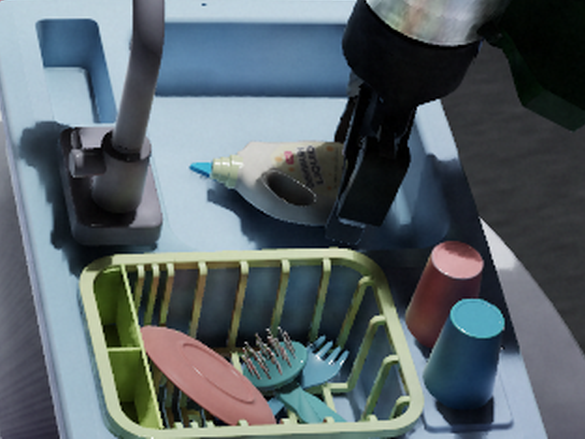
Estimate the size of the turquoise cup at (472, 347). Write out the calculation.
Physical size ≈ 6.4 cm
Opposite edges: (446, 406), (492, 304)
Size in the image = √((492 − 446)² + (406 − 304)²) = 112 px
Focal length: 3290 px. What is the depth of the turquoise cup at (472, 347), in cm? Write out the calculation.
Distance from the camera = focal length × physical size / size in the image = 3290 × 6.4 / 112 = 188.0 cm
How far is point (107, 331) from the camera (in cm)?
188.7
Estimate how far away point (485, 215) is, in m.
3.690
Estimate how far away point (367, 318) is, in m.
1.911
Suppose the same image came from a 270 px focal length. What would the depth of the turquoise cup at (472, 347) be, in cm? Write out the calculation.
Distance from the camera = focal length × physical size / size in the image = 270 × 6.4 / 112 = 15.4 cm
